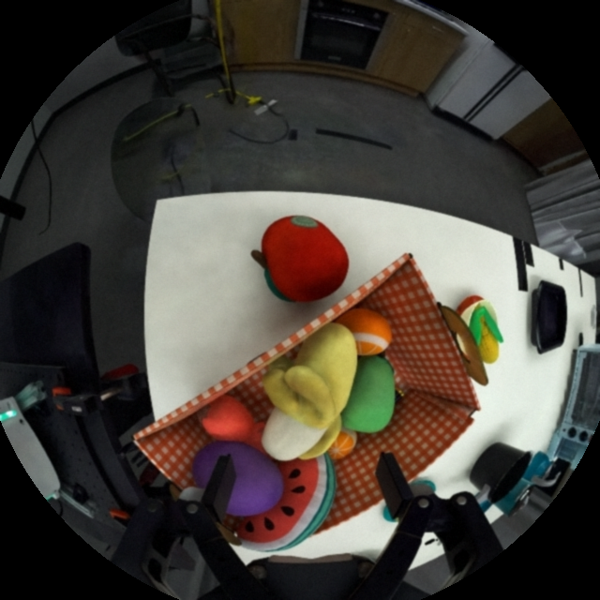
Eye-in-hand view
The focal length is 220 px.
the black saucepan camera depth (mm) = 222
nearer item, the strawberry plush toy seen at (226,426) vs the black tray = strawberry plush toy
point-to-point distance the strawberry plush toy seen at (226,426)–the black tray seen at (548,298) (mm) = 685
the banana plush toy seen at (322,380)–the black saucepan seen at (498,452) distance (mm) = 427
